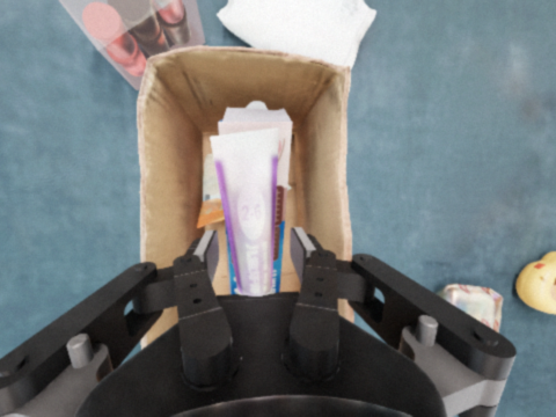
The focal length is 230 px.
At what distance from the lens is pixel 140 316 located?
9.8cm

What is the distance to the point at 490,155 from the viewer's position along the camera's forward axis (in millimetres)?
344

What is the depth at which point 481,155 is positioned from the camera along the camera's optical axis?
34.3 cm

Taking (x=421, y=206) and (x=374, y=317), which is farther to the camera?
(x=421, y=206)

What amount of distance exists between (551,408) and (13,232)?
781mm

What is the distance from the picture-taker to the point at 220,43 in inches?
11.59

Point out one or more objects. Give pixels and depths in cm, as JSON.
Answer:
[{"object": "yellow tape measure", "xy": [543, 293], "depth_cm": 32.4}]

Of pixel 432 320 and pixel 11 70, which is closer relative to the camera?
pixel 432 320

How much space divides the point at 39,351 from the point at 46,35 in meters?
0.395

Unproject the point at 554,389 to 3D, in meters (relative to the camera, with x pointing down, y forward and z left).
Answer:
(0.264, 0.369, -0.400)

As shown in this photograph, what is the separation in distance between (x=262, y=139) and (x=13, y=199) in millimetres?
335

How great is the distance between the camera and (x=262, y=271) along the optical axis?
0.196 m

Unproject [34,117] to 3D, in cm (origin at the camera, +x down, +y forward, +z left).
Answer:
(-11.2, 26.9, 30.3)

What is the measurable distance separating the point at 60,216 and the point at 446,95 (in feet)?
1.739

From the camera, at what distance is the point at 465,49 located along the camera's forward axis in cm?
33.5

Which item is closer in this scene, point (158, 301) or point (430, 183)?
point (158, 301)

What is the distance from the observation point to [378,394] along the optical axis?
0.174 feet

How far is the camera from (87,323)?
2.67 inches
